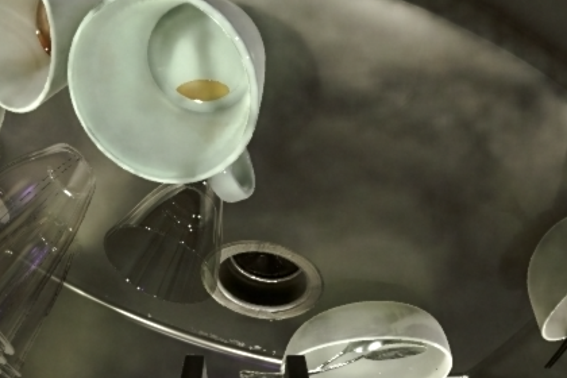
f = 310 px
Question: Where is the small glass located at 173,261 left-right relative to the gripper fingers, and how far?
Answer: I'd say 5.4 cm to the left.

Question: Would moving the gripper 4 cm in its pointing direction leave it still before the white bowl located at 377,332? Return a boolean.
Answer: true

Question: Tell me whether the jaws would still fall short of the small glass located at 173,261 once pushed 20 cm along their axis. Return a boolean.
Answer: false

Question: Compute the distance along the gripper's forward axis from the finger tips to the white mug located at 192,112.
Answer: 10.6 cm from the fingertips.

